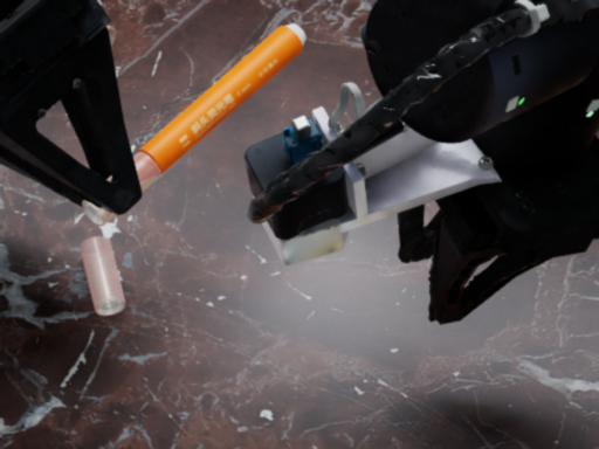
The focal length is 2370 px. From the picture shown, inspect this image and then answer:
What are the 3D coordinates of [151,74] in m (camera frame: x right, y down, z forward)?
(-0.073, -0.074, 1.162)

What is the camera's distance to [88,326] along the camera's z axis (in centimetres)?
108.7

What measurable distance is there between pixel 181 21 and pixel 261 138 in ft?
0.276

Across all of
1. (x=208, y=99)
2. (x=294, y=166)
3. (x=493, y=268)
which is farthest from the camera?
(x=208, y=99)

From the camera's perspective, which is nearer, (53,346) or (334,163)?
(334,163)

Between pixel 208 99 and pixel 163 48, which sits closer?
pixel 208 99

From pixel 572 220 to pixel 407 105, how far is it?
0.537ft

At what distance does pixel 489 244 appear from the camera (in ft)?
3.037

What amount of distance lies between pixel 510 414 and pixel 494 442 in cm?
1.6

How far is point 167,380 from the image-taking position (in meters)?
1.068

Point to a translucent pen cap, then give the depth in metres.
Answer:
(100, 268), 1.086 metres

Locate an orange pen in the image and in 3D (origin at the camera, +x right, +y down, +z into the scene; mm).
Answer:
[248,69], at (-23, -70, 1070)

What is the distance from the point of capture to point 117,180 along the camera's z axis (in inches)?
40.52

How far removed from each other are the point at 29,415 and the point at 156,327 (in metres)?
0.070

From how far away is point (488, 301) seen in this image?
107.5 cm

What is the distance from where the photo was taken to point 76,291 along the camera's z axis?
1098 millimetres

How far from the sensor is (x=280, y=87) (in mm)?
1151

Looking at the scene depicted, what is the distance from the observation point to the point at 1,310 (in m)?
1.096

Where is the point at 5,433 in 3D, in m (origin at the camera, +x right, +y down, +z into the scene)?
(-0.132, 0.094, 1.060)
